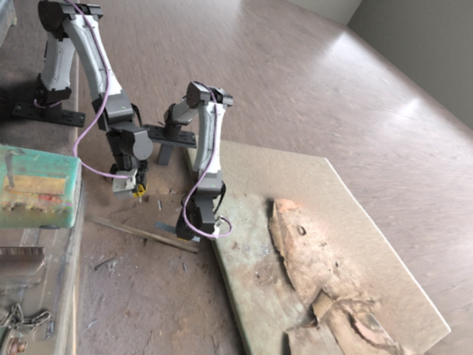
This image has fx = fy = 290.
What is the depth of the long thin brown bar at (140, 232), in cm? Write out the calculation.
Physical size ~ 37.7 cm
Edges: (87, 216), (198, 251)
Apparent size = sqrt((198 - 87)**2 + (251 - 216)**2) = 116 px
Distance from the camera = focal length * physical size / apparent size = 290 * 37.7 / 116 = 94.2 cm
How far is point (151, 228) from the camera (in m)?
0.986
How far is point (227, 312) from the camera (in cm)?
88.2
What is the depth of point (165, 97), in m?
1.541
